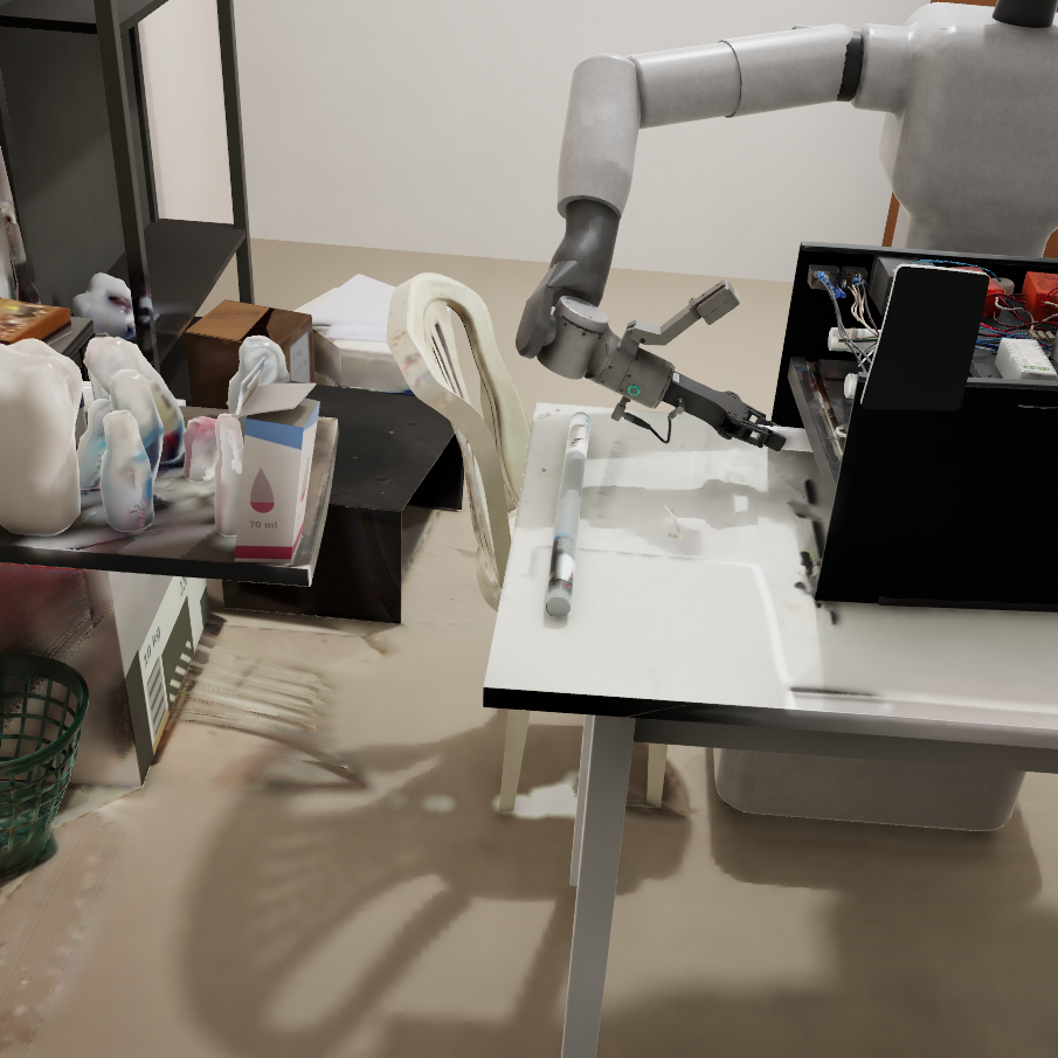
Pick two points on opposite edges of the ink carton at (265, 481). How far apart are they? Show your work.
Physical span ≈ 15.8 cm
Edges: (254, 562), (279, 383)
Span in the image = √((279 - 254)² + (562 - 383)²) = 181 px
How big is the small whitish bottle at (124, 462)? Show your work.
Physical span ≈ 11.0 cm
Edges: (121, 410), (129, 531)
Span in the image = √((129 - 121)² + (531 - 410)²) = 121 px
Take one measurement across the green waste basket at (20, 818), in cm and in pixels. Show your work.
Physical span ≈ 28.4 cm
Edges: (44, 657), (44, 846)
Span in the image = 846 - 657 = 189 px
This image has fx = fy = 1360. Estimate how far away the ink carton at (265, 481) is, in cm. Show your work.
Distance = focal length · physical span / span in the image = 1360 · 15.8 / 181 = 118.7 cm
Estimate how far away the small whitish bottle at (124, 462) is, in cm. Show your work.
Distance = focal length · physical span / span in the image = 1360 · 11.0 / 121 = 123.6 cm
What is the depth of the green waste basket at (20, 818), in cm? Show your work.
Distance = focal length · physical span / span in the image = 1360 · 28.4 / 189 = 204.4 cm
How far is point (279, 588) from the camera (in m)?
2.523
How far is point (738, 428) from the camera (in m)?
1.524
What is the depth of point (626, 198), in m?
1.562
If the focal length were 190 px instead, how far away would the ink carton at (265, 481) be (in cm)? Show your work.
Distance = focal length · physical span / span in the image = 190 · 15.8 / 181 = 16.6 cm
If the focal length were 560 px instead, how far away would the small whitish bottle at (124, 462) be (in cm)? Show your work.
Distance = focal length · physical span / span in the image = 560 · 11.0 / 121 = 50.9 cm
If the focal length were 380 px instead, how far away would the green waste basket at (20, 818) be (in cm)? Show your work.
Distance = focal length · physical span / span in the image = 380 · 28.4 / 189 = 57.1 cm
